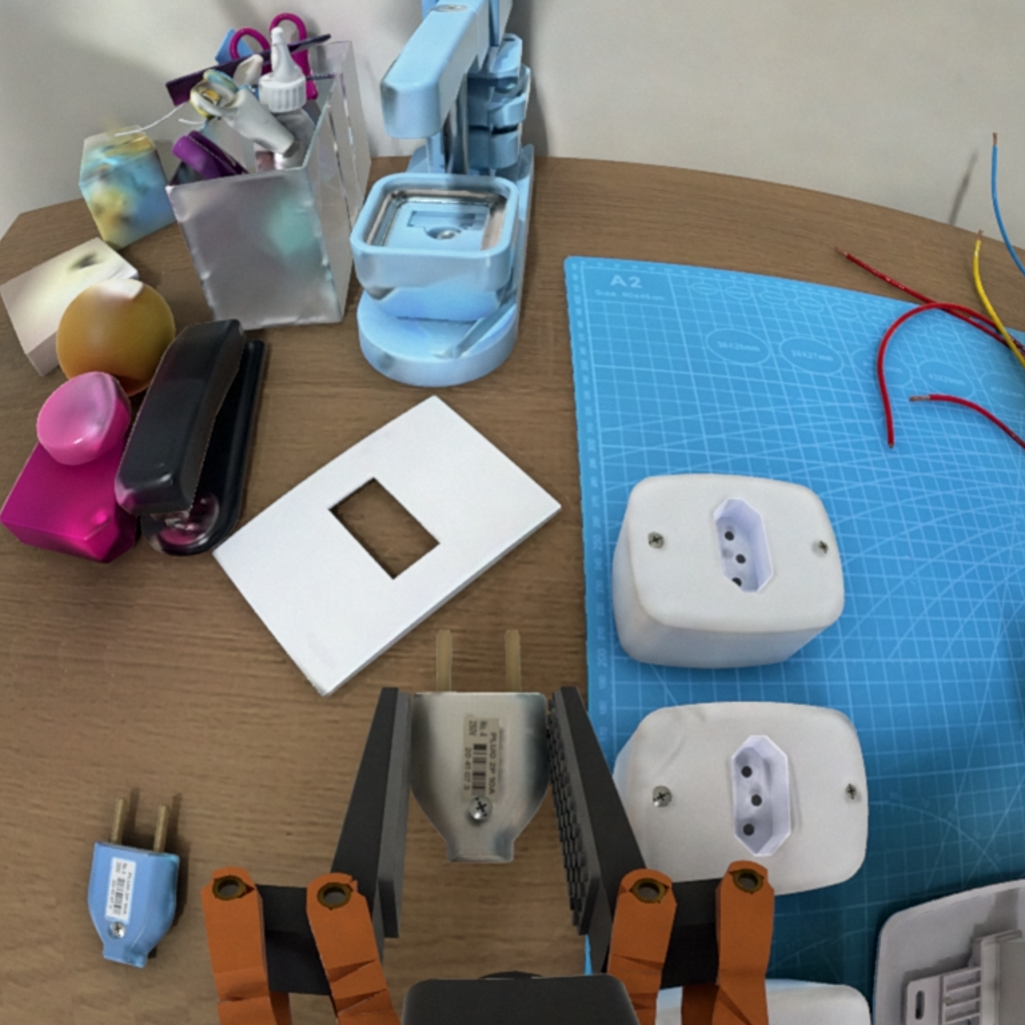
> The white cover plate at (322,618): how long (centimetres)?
12.5 centimetres.
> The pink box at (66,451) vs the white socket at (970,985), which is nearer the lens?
The white socket.
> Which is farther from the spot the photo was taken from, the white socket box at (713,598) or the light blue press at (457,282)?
The light blue press.
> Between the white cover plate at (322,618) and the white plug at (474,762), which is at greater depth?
The white cover plate.
